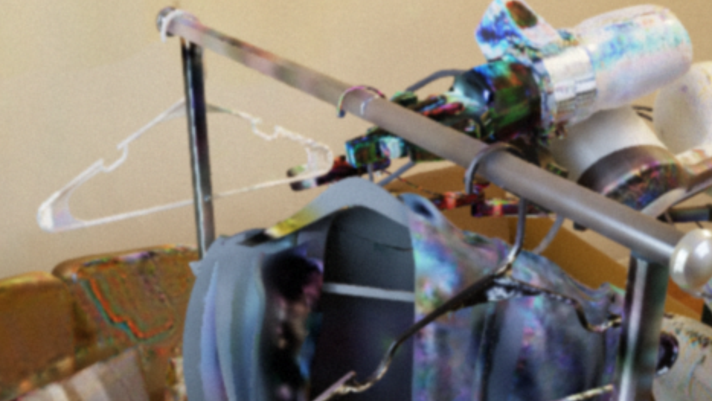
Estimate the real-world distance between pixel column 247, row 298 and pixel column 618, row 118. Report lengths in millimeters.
395 mm
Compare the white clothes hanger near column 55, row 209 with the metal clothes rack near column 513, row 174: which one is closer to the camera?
the metal clothes rack
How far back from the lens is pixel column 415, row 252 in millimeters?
827 mm
